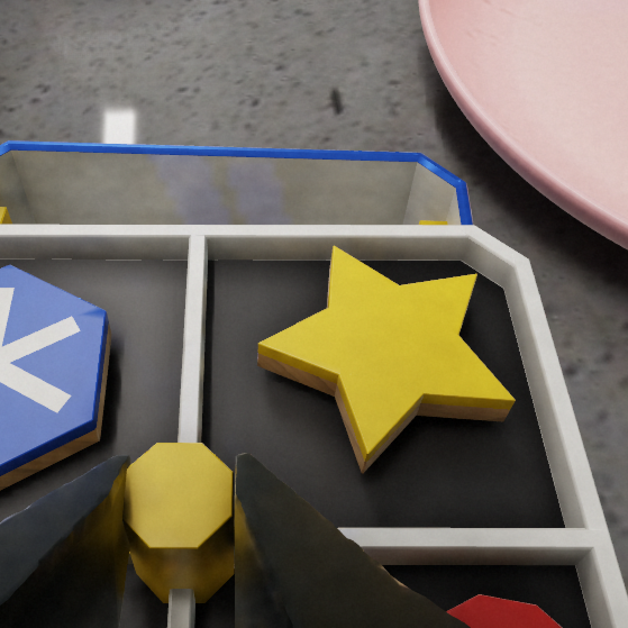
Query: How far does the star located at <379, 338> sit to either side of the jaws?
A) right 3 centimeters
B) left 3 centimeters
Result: A
